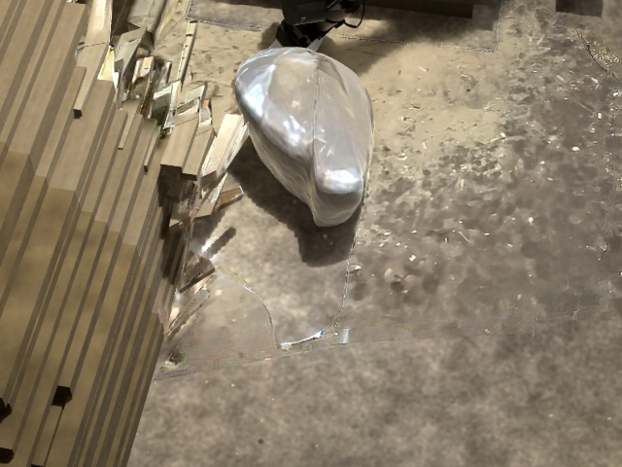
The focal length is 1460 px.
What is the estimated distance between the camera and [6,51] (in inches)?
79.38

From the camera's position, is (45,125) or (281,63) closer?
(45,125)

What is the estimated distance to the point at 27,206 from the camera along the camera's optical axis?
1.985 m

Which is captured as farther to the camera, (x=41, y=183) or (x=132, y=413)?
(x=132, y=413)

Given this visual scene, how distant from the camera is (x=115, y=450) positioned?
213.6 centimetres

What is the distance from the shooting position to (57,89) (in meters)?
2.057

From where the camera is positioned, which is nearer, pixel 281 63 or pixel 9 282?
pixel 9 282

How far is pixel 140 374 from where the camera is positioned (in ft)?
7.254

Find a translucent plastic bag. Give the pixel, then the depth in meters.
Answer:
(290, 126), 2.336 meters

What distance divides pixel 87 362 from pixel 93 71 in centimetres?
43.3

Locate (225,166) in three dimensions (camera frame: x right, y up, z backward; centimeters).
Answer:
(-13.5, 10.6, -231.6)

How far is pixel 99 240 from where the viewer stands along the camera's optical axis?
2061 mm

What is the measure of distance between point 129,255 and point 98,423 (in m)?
0.249

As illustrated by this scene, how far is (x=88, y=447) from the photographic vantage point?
1.990 meters

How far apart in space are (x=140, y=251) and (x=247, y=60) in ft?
1.455

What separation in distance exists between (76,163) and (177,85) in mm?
297

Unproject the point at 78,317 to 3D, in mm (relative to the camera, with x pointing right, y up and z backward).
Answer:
(-321, -116, -2004)

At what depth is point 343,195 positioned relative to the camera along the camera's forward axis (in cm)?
228.8
